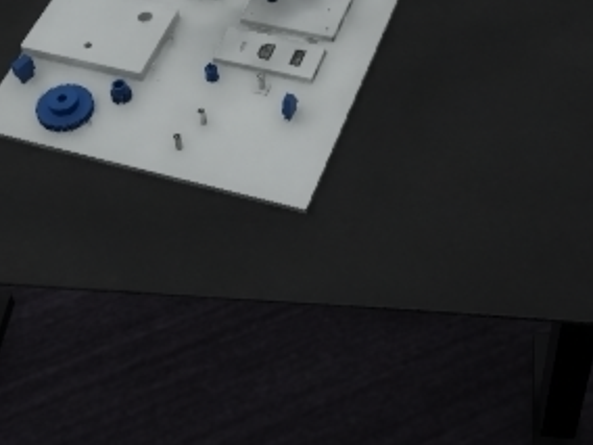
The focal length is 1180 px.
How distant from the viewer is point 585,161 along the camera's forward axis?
1189mm

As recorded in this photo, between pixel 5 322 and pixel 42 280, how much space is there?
0.887m

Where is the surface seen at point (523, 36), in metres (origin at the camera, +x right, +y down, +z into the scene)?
(0.251, -0.206, 1.297)

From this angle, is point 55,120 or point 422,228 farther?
point 55,120

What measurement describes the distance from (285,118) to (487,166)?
216 mm

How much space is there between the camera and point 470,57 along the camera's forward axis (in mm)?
1285

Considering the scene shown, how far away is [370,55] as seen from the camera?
50.62 inches

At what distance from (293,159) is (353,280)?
155 millimetres

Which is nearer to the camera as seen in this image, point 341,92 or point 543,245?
point 543,245

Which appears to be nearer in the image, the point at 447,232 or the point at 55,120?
the point at 447,232

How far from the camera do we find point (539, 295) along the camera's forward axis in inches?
43.38

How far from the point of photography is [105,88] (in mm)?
1286

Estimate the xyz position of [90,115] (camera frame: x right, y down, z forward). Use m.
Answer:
(-0.220, -0.114, 1.262)

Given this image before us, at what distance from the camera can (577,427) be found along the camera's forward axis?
1.753 meters

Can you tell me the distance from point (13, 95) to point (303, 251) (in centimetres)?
38.6

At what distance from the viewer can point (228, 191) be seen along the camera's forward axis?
3.909 ft

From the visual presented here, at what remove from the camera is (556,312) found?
109.0cm
